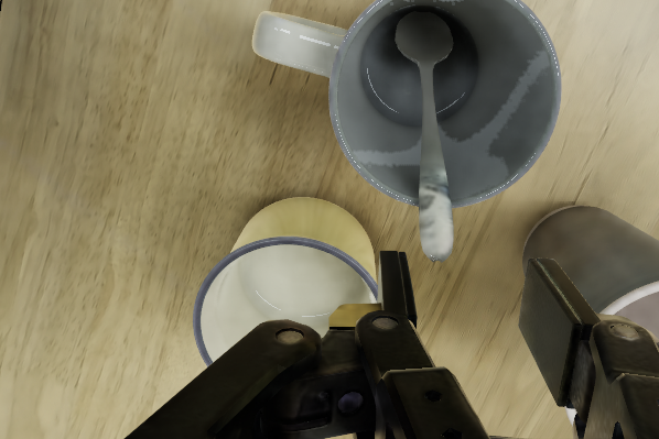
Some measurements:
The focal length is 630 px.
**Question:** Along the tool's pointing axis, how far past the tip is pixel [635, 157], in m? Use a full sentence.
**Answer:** In the pointing direction, the distance still to close between the jaws and pixel [635, 157] is 0.201 m.

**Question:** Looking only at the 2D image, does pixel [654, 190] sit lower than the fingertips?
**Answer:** No.

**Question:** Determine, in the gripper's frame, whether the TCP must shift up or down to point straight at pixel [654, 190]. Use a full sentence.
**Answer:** For pointing at pixel [654, 190], the required vertical shift in the end effector's frame is down.

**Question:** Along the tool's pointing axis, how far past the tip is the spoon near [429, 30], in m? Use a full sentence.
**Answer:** In the pointing direction, the distance still to close between the jaws and the spoon near [429, 30] is 0.179 m.

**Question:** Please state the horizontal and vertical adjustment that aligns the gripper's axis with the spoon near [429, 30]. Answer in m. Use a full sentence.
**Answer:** Aligning the claw with the spoon near [429, 30] in the gripper frame takes 0.007 m to the right and 0.057 m up.

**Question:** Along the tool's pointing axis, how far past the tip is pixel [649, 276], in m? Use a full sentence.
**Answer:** In the pointing direction, the distance still to close between the jaws and pixel [649, 276] is 0.075 m.

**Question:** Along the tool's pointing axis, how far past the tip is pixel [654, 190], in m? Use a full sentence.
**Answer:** In the pointing direction, the distance still to close between the jaws and pixel [654, 190] is 0.200 m.

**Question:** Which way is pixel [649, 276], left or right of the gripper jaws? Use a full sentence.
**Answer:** In this image, pixel [649, 276] sits on the gripper's right.

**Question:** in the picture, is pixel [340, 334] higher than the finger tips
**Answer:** No.

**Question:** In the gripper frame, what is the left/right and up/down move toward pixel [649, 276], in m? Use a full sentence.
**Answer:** Aligning the claw with pixel [649, 276] in the end effector's frame takes 0.088 m to the right and 0.032 m down.

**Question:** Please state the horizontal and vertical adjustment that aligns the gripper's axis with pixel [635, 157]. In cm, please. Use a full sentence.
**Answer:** To center pixel [635, 157] on the tool axis, the gripper moves 13.2 cm to the right and 1.5 cm down.

